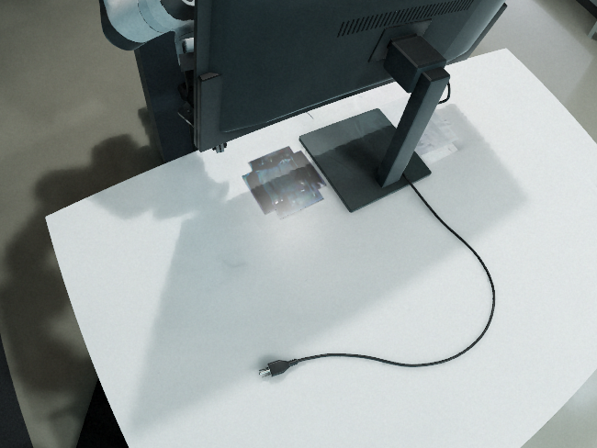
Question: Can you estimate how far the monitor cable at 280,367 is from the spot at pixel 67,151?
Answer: 157.4 centimetres

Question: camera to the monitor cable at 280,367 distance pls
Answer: 69.4 centimetres

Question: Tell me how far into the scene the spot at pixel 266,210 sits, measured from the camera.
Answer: 85.7 centimetres

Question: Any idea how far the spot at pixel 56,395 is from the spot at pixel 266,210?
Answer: 108.4 centimetres

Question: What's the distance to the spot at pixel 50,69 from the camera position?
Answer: 200.1 centimetres

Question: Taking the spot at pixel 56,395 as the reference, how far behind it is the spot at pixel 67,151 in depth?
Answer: 48.3 centimetres

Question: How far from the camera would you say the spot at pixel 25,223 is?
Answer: 156.2 centimetres

